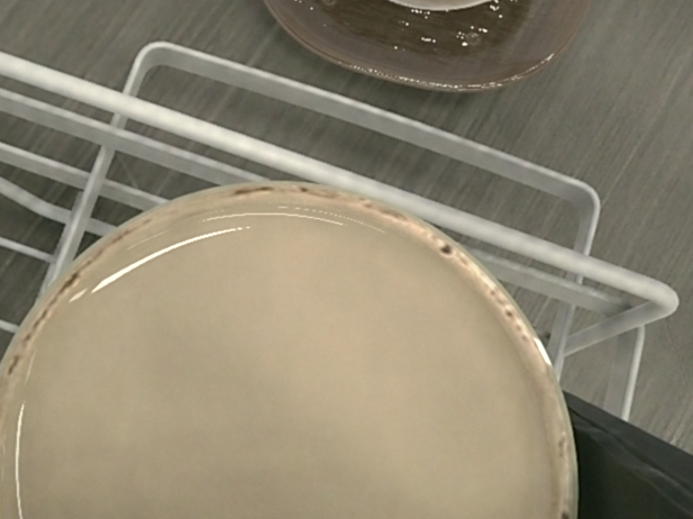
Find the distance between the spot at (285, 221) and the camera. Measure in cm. I'd say 12 cm.
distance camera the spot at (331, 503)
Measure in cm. It's 11 cm away.
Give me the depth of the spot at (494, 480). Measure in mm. Approximately 115 mm.
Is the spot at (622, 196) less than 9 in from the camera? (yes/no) No.
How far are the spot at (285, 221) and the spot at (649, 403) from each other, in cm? Looks like 29 cm.
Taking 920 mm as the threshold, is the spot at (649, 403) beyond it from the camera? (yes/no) No.
